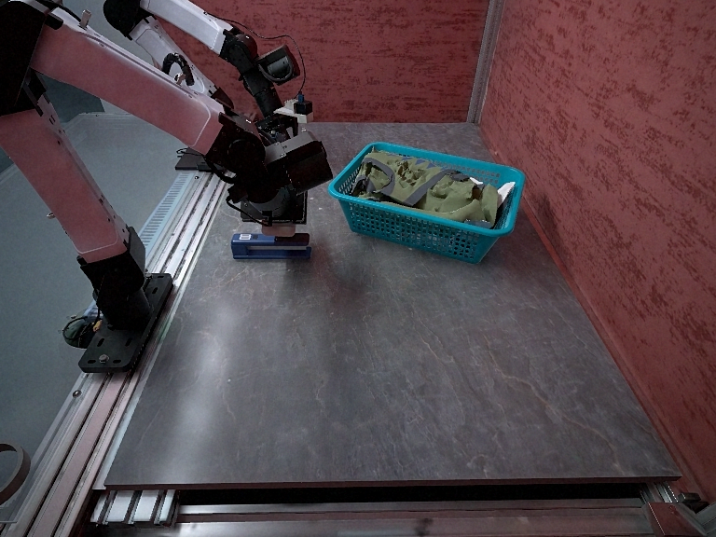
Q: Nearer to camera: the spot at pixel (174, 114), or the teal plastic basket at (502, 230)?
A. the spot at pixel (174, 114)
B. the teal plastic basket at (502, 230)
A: A
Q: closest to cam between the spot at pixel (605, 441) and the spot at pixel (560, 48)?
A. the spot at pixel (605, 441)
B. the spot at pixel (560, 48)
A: A
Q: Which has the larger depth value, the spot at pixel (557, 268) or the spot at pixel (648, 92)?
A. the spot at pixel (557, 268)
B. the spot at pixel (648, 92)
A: A
